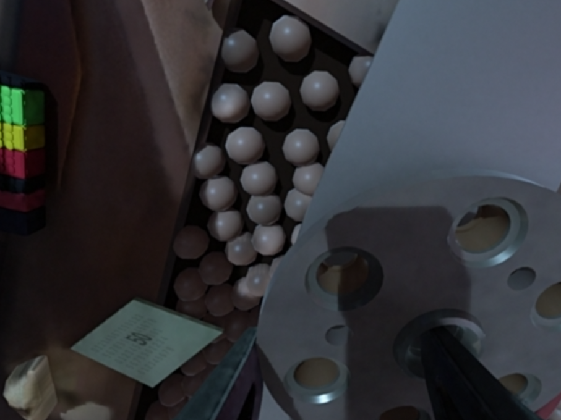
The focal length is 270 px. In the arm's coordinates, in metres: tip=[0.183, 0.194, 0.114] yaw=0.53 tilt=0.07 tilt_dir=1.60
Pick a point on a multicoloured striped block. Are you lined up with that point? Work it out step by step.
Multicoloured striped block: pixel (15, 163)
Spot straight below the gripper: (334, 278)
Gap right in the image ≈ -0.144 m
Gap up in the image ≈ 0.055 m
Image right, in the arm's axes = (cos(yaw), sin(yaw)) = (cos(0.53), sin(0.53)) = (0.863, 0.506)
Image up, in the arm's axes = (-sin(yaw), cos(yaw)) = (-0.506, 0.863)
Move = gap right * image right + gap up * image up = -0.144 * (0.863, 0.506) + 0.055 * (-0.506, 0.863) = (-0.152, -0.025) m
Goal = tip + move = (0.183, 0.194) + (-0.152, -0.025) = (0.031, 0.169) m
Length of the move = sqrt((-0.152)^2 + (-0.025)^2) = 0.154 m
Lined up (within 0.02 m)? 0.154 >= 0.02, so no
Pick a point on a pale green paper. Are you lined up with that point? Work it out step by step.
Pale green paper: pixel (143, 327)
Spot straight below the gripper: (334, 278)
Gap right in the image ≈ -0.117 m
Gap up in the image ≈ -0.053 m
Image right, in the arm's axes = (cos(yaw), sin(yaw)) = (cos(0.53), sin(0.53)) = (0.863, 0.506)
Image up, in the arm's axes = (-sin(yaw), cos(yaw)) = (-0.506, 0.863)
Move = gap right * image right + gap up * image up = -0.117 * (0.863, 0.506) + (-0.053) * (-0.506, 0.863) = (-0.074, -0.105) m
Goal = tip + move = (0.183, 0.194) + (-0.074, -0.105) = (0.109, 0.089) m
Length of the move = sqrt((-0.074)^2 + (-0.105)^2) = 0.128 m
Lined up (within 0.02 m)? 0.128 >= 0.02, so no
